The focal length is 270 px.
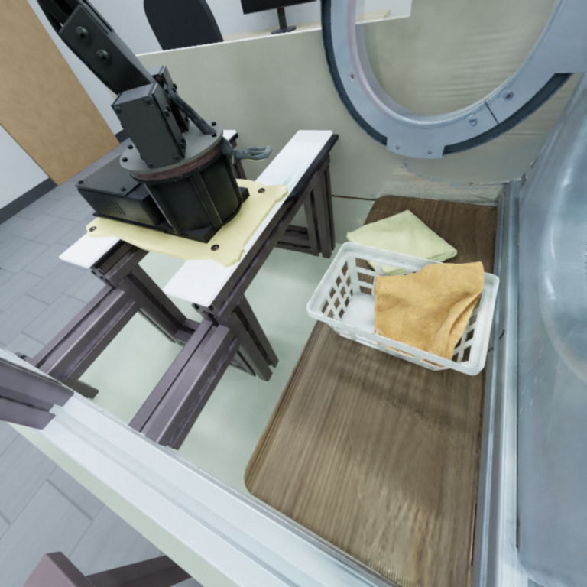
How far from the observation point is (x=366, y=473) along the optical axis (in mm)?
229

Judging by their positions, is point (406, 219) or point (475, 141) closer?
point (475, 141)

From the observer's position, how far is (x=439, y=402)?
251mm

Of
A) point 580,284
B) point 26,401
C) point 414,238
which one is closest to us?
point 580,284

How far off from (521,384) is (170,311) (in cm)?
44.2

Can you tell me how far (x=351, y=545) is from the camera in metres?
0.20

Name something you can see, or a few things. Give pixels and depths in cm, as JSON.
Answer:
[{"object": "white basket", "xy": [355, 322], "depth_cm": 31.3}]

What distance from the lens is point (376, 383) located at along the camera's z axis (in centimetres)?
27.1

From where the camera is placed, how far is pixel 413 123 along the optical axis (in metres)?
0.31

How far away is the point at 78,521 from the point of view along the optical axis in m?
1.00

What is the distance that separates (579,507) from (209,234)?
1.025ft

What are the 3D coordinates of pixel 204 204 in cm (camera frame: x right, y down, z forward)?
(-8.6, -8.6, 26.6)

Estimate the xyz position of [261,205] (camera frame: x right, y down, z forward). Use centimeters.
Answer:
(-3.6, -9.8, 30.9)

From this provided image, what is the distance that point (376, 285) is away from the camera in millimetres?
295

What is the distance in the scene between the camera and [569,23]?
0.20 m

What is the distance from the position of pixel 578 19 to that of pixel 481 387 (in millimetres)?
289

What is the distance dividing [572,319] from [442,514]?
0.548ft

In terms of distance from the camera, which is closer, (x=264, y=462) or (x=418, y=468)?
(x=418, y=468)
